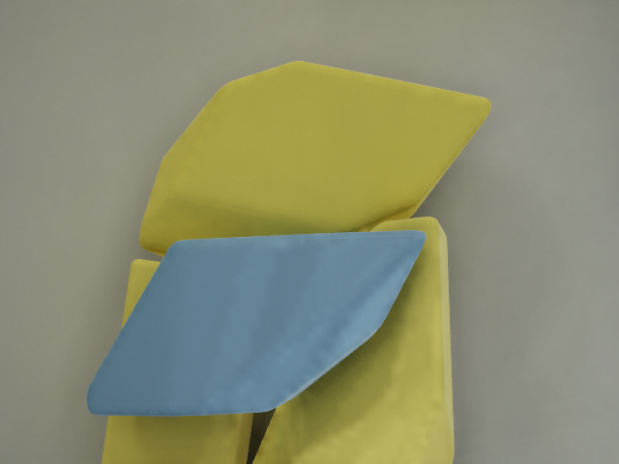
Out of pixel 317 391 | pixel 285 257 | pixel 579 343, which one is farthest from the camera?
pixel 579 343

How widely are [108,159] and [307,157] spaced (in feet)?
0.361

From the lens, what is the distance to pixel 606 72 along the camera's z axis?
1.837 feet

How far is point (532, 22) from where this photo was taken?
1.848 feet

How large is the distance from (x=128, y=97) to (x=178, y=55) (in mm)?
28

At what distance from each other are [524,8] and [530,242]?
3.84 inches

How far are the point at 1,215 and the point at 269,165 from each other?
137 millimetres

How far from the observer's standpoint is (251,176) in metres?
0.499

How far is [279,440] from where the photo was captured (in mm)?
497

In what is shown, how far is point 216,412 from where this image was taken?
0.442 m

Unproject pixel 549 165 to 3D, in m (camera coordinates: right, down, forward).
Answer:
(0.099, -0.027, 0.558)

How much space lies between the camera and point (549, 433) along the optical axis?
55.0 cm

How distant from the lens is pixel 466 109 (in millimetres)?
496

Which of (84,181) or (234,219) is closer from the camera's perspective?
(234,219)

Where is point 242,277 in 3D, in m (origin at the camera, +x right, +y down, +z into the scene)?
(-0.022, 0.015, 0.439)

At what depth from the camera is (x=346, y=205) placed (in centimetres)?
49.6

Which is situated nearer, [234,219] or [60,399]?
[234,219]
